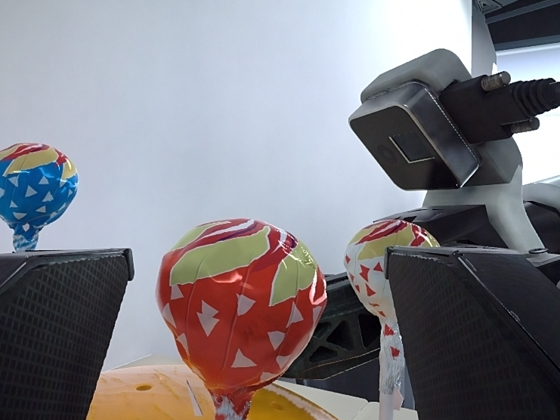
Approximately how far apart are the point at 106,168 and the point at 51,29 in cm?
22.2

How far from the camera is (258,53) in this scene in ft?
3.94

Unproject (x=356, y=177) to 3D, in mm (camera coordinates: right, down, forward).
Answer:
(292, -123, 1816)

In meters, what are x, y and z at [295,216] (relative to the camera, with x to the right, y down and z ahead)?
(0.046, 0.019, 1.390)

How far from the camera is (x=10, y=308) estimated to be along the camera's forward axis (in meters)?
0.05

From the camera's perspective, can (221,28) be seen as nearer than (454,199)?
No

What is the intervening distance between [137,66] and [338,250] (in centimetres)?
102.5

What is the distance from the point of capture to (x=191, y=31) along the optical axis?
0.98m

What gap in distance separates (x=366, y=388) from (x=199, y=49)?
0.94 metres

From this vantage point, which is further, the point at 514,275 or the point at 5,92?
the point at 5,92

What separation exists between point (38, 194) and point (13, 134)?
0.62 meters

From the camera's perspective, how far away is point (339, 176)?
5.491 ft

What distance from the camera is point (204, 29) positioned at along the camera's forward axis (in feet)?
3.33

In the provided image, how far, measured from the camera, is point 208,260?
0.222 ft

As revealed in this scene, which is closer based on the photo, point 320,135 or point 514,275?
point 514,275

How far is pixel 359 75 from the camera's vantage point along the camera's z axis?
72.12 inches

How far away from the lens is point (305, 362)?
158 millimetres
